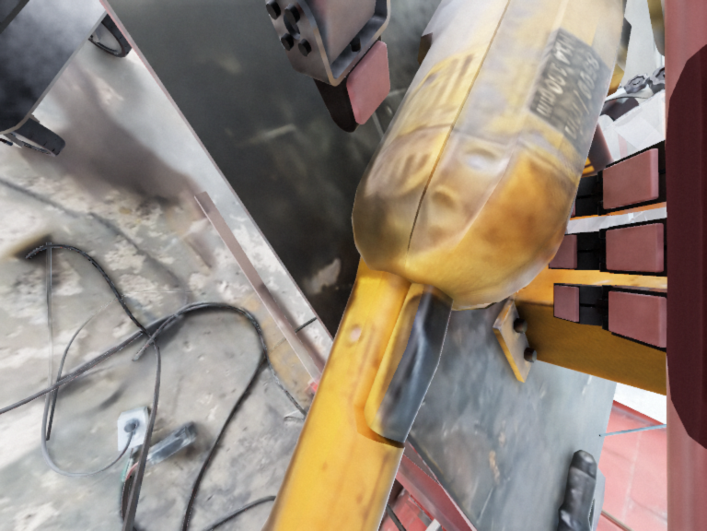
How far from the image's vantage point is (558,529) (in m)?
0.34

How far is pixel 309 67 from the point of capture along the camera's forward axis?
0.08 meters

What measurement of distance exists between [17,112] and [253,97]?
74.3 centimetres

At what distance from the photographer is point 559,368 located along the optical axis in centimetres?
35.9

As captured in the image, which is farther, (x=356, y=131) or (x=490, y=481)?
(x=490, y=481)

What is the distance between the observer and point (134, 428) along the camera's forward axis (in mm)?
709

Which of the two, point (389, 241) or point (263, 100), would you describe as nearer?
point (389, 241)

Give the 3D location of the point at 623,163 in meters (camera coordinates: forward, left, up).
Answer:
(0.125, -0.144, 0.054)

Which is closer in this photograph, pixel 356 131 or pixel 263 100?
pixel 263 100

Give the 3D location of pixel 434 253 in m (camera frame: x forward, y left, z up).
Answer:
(0.093, -0.032, 0.005)

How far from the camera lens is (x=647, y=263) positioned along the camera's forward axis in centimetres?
11.8

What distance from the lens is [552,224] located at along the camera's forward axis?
8.6cm

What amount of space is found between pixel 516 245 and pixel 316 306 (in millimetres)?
103

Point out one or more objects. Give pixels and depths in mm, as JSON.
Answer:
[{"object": "black cable", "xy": [170, 319], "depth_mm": 801}, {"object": "white power socket box", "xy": [143, 422], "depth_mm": 740}, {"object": "yellow angle grinder", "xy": [449, 230], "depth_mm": 89}, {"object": "transparent electrical connector", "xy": [159, 455], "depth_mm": 764}]

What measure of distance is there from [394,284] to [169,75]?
137 mm

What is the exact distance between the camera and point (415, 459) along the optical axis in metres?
1.12

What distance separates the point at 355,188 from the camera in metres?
0.16

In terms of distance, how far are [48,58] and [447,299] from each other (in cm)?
90.1
